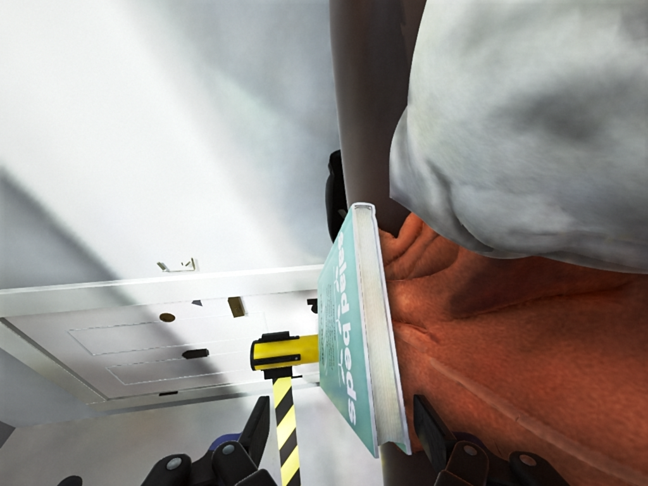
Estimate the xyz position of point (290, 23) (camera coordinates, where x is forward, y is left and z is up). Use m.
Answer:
(0.532, 0.075, 0.496)

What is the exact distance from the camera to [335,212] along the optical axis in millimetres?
604

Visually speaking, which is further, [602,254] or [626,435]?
[626,435]

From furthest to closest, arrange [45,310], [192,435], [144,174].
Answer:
[192,435], [45,310], [144,174]

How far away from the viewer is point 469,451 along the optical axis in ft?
0.314

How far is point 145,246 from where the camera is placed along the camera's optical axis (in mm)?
822

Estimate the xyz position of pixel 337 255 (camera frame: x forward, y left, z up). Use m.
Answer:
(0.236, -0.014, -0.013)

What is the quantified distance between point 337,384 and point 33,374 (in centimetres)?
181.2

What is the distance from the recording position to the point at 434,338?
14.2cm

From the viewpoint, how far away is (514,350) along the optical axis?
0.121 m

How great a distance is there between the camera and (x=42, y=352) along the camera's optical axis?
105.6 centimetres

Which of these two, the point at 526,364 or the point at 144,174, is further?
the point at 144,174

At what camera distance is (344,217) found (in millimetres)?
555

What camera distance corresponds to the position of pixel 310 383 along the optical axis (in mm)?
1624

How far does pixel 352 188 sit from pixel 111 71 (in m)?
0.675

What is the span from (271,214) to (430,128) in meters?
0.798

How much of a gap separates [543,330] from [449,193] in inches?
4.54
